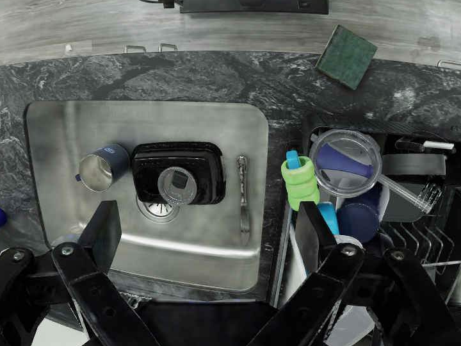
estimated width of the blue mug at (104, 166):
0.086 m
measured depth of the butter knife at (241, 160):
0.687 m
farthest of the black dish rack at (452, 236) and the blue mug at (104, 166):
The blue mug
